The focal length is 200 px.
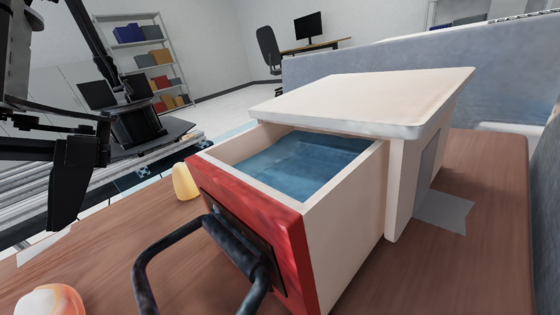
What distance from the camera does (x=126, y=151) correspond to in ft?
1.306

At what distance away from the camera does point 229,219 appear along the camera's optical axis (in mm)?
126

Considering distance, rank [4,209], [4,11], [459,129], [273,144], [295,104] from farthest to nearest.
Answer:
[4,209]
[459,129]
[273,144]
[295,104]
[4,11]

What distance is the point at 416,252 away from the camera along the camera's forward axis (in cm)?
14.3

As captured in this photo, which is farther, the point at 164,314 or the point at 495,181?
the point at 495,181

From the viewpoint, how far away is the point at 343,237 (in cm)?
11.0

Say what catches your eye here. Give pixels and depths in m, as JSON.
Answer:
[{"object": "wooden drawer cabinet", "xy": [364, 101], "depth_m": 0.144}]

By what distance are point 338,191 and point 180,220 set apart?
19.4 centimetres

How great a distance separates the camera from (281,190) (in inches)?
5.10

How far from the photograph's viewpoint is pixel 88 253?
20.5 centimetres

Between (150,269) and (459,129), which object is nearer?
(150,269)

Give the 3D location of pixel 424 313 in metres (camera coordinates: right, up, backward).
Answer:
(0.080, -0.086, -0.113)

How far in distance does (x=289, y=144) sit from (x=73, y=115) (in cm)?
14.2

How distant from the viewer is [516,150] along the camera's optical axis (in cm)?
21.7

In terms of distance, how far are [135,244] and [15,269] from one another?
125mm

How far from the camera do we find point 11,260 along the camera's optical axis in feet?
0.716

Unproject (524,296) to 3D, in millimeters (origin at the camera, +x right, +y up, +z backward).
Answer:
(133, -76, -111)

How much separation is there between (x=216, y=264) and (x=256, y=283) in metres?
0.080
